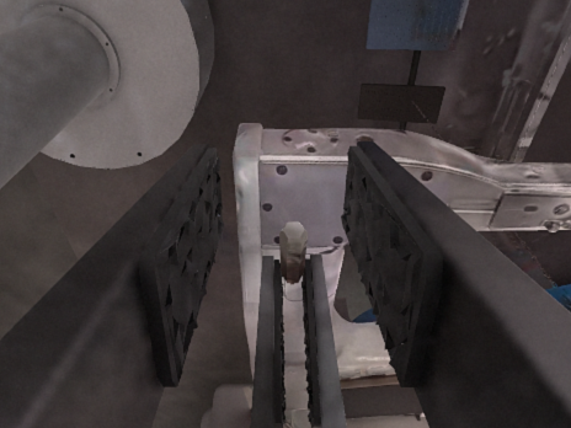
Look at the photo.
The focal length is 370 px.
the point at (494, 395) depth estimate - 34 mm
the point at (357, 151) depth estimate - 85 mm
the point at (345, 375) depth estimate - 435 mm
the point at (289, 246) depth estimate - 109 mm
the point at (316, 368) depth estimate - 111 mm
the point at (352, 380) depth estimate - 430 mm
